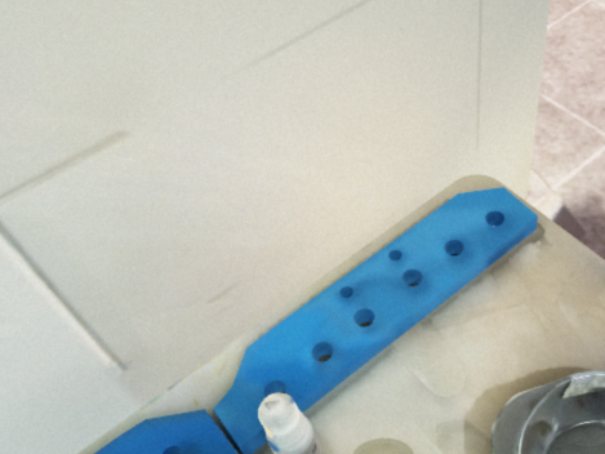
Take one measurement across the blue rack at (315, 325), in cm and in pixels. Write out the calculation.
True span ≈ 21.4 cm
Edge pixels: (221, 422), (511, 193)
Span in pixels = sqrt((511 - 221)^2 + (422 - 193)^2) = 370 px
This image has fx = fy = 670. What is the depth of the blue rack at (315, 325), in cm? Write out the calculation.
Depth = focal length * true span / span in pixels = 670 * 21.4 / 370 = 38.8 cm
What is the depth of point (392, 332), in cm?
36.7
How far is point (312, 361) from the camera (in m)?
0.356
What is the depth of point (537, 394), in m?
0.321
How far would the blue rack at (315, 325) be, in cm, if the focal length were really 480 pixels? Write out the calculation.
Depth = focal length * true span / span in pixels = 480 * 21.4 / 370 = 27.8 cm
